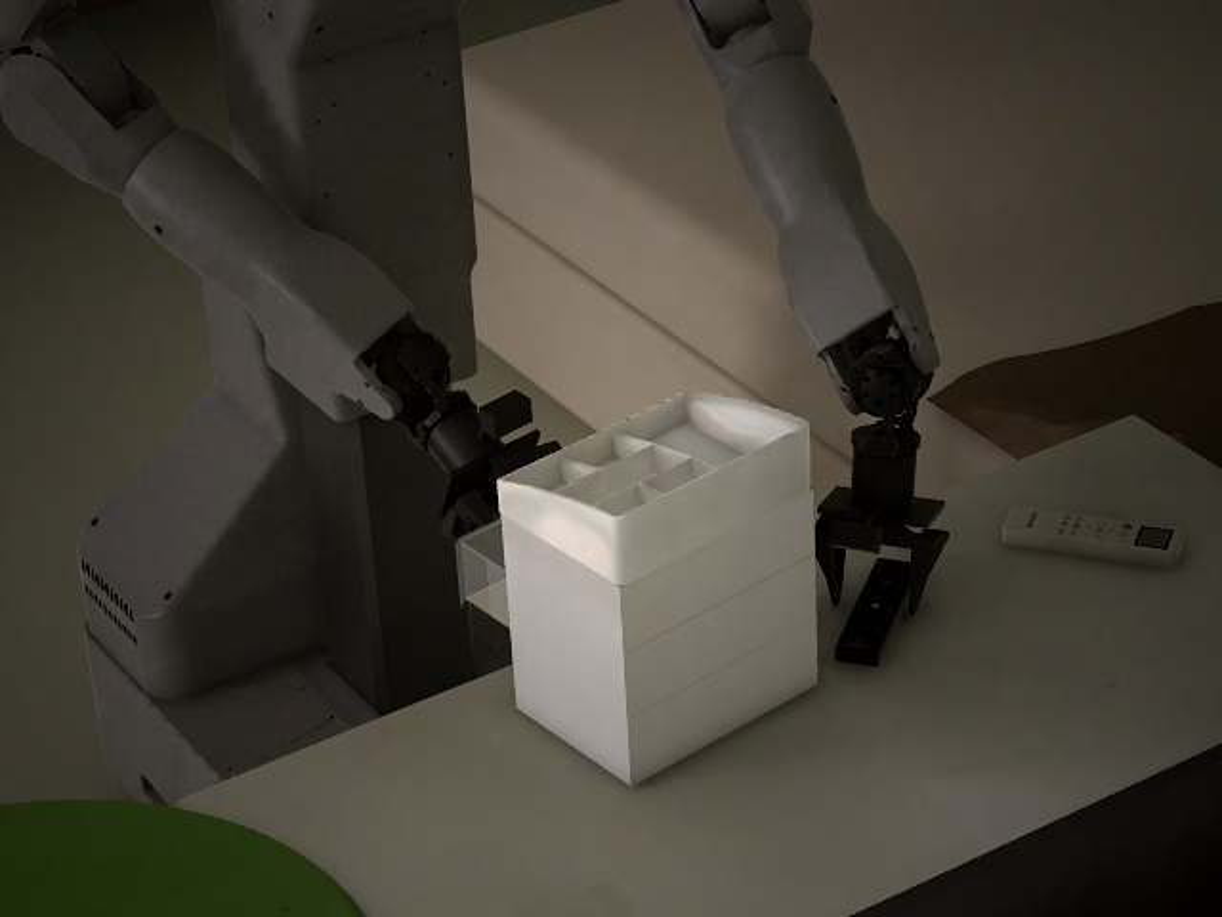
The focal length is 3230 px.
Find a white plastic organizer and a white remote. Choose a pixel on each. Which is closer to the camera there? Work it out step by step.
White plastic organizer: pixel (711, 577), depth: about 270.0 cm
White remote: pixel (1074, 526), depth: about 301.2 cm
Comparison: 270.0 < 301.2
Closer: white plastic organizer
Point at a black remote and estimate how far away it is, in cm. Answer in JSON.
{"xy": [873, 623], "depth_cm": 289.9}
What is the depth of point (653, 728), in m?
2.727
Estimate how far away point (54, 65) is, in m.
2.994
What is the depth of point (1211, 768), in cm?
277.4
